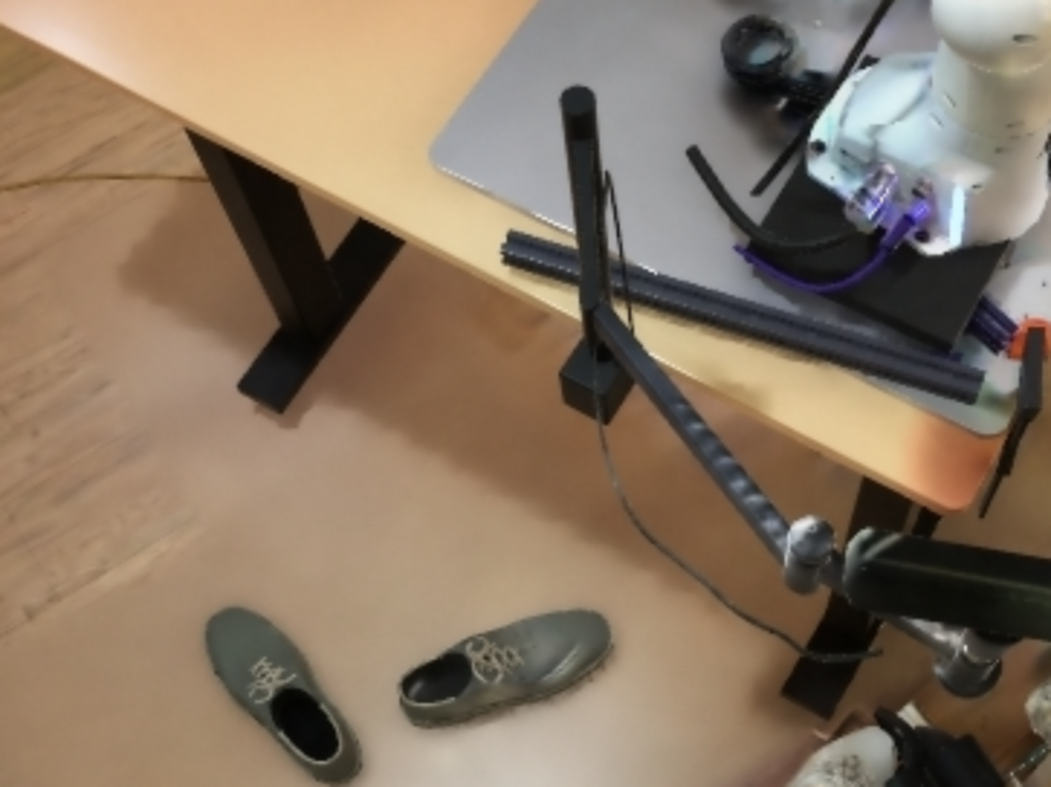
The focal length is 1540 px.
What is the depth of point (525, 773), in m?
2.097
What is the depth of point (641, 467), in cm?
225.4
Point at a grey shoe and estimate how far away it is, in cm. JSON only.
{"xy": [233, 632], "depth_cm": 212.9}
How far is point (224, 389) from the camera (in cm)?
232.2
